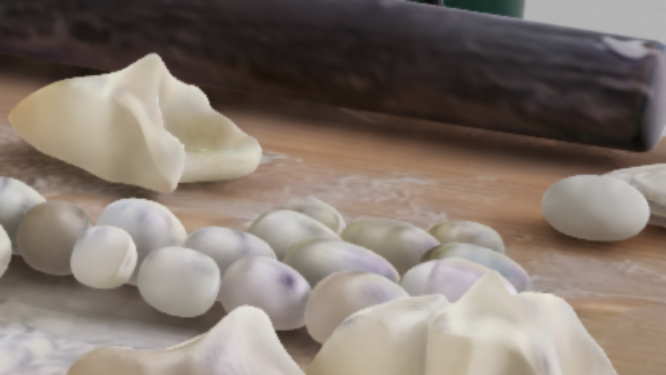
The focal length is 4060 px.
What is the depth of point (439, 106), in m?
0.859
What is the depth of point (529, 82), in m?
0.848
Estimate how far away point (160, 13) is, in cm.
87.5
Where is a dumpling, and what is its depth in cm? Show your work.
Location: (160, 112)
Opposite edges: (121, 70), (146, 189)
Apparent size = √((146 − 121)² + (189 − 70)²) = 122 px
True size ≈ 2.4 cm
Distance = focal length × true size / apparent size = 4060 × 2.4 / 122 = 79.9 cm
